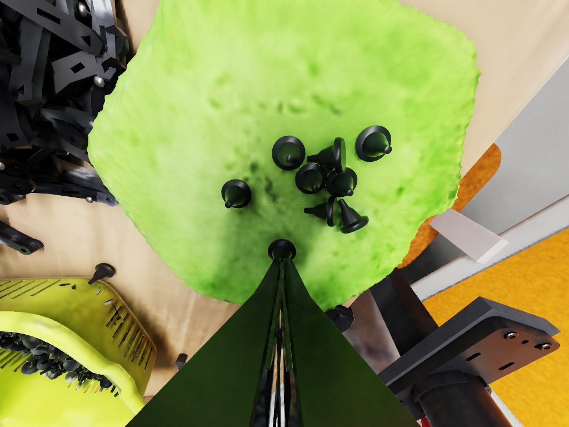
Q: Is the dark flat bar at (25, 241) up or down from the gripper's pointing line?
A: down
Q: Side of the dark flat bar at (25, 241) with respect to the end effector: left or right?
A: left
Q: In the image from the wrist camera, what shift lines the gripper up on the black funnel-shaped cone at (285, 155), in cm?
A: 0.2 to the right, 5.6 up
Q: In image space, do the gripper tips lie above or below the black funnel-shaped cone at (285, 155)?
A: below
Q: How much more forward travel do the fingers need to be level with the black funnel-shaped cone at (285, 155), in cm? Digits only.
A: 0.7
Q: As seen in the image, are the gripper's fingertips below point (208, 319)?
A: no
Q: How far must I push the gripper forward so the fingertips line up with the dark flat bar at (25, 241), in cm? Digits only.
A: 4.9
